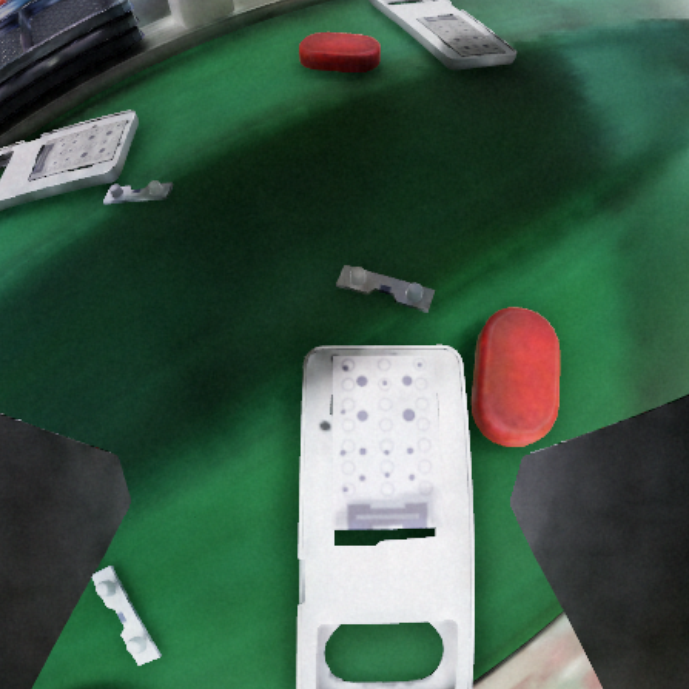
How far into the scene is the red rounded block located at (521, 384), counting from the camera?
Close to 159 millimetres.
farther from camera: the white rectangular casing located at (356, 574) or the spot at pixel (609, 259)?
That's the spot at pixel (609, 259).
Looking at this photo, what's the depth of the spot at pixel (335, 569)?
It's roughly 138 millimetres from the lens.
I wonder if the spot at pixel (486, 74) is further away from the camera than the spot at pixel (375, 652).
Yes.
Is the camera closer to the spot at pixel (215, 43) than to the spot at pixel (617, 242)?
No.
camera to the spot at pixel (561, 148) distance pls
The depth is 232 millimetres.
